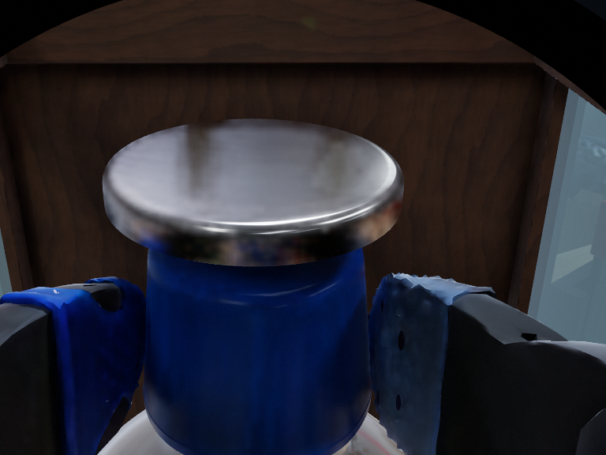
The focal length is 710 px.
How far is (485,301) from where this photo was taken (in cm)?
9.9

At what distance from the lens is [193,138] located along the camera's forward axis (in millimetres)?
119

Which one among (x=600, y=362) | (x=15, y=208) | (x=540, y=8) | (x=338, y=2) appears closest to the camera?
(x=540, y=8)

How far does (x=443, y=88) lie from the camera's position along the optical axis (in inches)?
6.80

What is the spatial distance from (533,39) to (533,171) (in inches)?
6.78

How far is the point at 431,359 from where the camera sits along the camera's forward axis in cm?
10.3

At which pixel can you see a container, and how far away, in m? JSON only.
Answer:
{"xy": [259, 215], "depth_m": 0.093}

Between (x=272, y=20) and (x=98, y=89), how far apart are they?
1.83 inches

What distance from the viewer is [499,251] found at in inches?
7.60

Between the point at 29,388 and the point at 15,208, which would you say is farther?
the point at 15,208

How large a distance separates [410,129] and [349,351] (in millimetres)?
80

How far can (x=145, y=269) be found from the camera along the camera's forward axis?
0.19 m

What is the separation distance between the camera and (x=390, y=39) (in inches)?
6.31

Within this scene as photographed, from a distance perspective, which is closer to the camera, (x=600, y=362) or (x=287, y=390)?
(x=600, y=362)

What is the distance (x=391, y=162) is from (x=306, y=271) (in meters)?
0.02

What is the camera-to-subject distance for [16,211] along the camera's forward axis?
0.18 meters

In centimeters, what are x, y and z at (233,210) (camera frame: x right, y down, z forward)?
(-0.9, -0.2, 9.4)

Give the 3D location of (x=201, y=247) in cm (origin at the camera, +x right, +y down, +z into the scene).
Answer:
(-1.3, 0.3, 9.2)
